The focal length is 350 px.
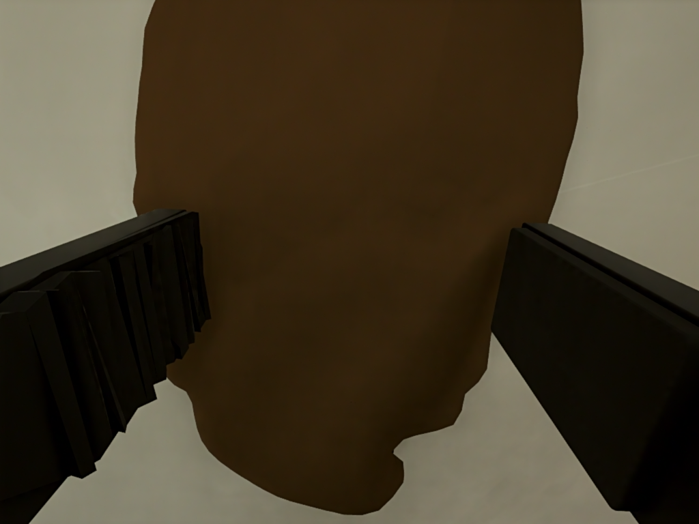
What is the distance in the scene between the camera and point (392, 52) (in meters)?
0.077

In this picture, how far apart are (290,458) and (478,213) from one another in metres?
0.095

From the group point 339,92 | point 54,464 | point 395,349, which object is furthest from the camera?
point 395,349

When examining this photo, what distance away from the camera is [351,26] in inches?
2.96

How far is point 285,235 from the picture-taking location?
93 mm

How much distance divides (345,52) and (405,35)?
1.4cm

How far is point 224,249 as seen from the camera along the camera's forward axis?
9.6cm

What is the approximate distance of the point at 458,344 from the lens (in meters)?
0.107

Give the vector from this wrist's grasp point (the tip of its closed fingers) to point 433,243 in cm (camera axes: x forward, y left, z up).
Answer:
(0.7, -2.1, 0.8)

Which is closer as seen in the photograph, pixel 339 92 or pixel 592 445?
pixel 592 445

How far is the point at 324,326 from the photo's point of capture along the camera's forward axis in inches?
3.99

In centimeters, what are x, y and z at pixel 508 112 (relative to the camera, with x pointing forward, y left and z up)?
(8.4, -3.9, 3.6)

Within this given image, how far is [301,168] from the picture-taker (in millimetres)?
84

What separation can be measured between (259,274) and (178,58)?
5.5cm

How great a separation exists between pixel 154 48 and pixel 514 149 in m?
0.091

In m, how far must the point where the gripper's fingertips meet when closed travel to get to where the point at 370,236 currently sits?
0.013

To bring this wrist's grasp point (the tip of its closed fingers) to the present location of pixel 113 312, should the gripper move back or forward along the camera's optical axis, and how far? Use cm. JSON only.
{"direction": "back", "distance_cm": 3.1}

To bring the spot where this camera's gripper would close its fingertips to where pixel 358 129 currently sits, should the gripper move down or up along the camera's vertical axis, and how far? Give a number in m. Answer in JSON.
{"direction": "up", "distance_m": 0.034}

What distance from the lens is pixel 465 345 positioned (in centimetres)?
10.8

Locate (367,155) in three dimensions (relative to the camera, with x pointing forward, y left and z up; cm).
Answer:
(8.2, -0.4, 2.5)

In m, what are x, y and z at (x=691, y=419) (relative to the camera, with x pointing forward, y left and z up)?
(0.039, -0.038, -0.018)

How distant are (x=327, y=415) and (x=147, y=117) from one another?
0.099 m

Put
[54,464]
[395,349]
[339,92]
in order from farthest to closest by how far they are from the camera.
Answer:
[395,349] > [339,92] > [54,464]

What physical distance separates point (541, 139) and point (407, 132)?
3.7 cm

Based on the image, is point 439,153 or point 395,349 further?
point 395,349

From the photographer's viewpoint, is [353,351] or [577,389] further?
[353,351]

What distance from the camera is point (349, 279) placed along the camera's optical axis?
9.5 cm
